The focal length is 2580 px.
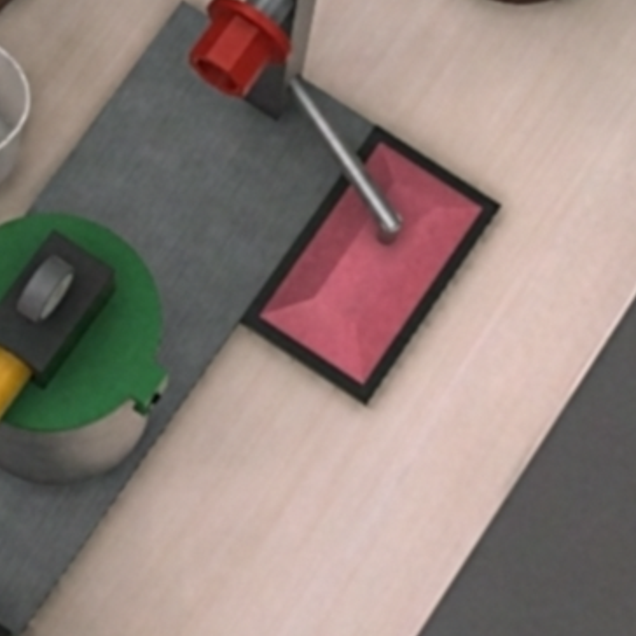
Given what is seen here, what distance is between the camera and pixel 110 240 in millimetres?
1328

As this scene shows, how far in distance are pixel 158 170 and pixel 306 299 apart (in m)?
0.120

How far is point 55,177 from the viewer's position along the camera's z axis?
1.504 m

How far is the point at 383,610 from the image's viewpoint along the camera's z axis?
4.785 ft

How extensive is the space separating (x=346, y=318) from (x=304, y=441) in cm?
7.4

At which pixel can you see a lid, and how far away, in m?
[27,285], 1.244 m

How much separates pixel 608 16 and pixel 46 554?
18.45 inches

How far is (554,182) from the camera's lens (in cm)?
153.2

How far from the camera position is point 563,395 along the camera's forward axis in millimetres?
1499

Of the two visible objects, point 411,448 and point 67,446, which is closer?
point 67,446

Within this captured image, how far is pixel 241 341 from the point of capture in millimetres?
1493

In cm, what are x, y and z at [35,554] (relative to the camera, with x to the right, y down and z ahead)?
(-15.8, 13.3, 144.6)

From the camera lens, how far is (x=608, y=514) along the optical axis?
83.21 inches

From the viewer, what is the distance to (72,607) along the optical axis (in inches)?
56.95

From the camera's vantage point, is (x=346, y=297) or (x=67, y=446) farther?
(x=346, y=297)

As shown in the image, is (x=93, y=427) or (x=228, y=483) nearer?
(x=93, y=427)

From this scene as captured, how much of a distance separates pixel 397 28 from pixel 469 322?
0.609 feet

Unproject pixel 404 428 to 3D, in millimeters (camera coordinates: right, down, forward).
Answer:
(50, 64, 1487)
